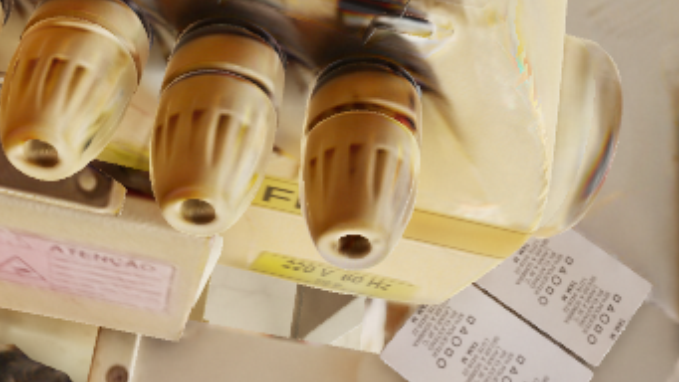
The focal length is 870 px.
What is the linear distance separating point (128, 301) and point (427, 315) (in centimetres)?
12.9

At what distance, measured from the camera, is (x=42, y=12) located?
0.554 ft

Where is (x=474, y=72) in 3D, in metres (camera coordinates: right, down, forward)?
(0.029, -0.026, 0.191)

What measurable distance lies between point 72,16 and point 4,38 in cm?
3.5

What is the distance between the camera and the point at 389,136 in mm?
172

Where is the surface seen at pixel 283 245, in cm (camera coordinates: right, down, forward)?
(-1.9, 1.8, 28.9)

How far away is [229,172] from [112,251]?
11.2 cm

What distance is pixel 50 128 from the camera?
0.152m

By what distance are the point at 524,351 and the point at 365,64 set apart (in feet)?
0.704

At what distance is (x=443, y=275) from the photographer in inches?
11.52

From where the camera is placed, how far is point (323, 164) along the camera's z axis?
0.168 m

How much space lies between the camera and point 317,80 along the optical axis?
0.633ft

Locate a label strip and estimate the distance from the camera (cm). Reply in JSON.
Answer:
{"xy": [468, 333], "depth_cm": 36.2}

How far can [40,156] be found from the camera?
160 mm

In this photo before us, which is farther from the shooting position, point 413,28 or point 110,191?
point 110,191

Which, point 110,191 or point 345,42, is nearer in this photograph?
point 345,42

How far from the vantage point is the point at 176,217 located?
160 mm
